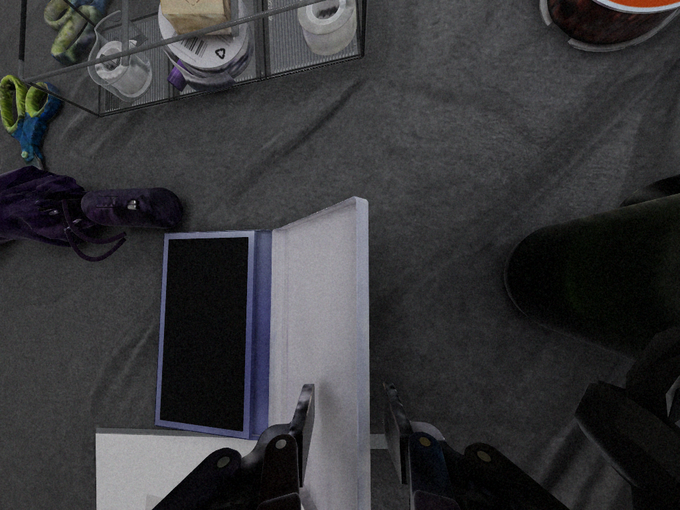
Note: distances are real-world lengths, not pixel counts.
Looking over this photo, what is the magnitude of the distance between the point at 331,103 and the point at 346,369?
0.230m

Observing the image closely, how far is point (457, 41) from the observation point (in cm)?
17.9

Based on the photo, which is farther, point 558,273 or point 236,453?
point 558,273

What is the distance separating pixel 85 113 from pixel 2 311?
27.1 centimetres

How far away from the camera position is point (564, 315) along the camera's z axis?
0.111 metres

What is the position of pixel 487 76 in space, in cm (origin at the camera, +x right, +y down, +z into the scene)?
(13.0, -15.8, 17.7)

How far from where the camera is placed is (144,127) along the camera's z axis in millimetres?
233

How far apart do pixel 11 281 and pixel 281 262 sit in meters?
0.365

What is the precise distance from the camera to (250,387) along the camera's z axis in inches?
7.36

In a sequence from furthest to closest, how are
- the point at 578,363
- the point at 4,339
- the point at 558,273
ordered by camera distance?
the point at 4,339 → the point at 578,363 → the point at 558,273

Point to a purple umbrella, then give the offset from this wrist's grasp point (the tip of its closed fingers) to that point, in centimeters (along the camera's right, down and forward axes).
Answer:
(29, 206), offset (-28.8, -13.2, 6.1)

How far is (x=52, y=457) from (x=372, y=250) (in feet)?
1.410

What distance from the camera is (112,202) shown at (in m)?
0.184

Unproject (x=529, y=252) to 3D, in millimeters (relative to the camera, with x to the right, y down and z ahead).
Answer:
(127, -2, 134)

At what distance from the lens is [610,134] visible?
160 mm

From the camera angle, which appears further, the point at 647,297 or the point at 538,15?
the point at 538,15

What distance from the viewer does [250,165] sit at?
0.680 feet

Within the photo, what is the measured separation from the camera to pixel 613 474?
0.139 m
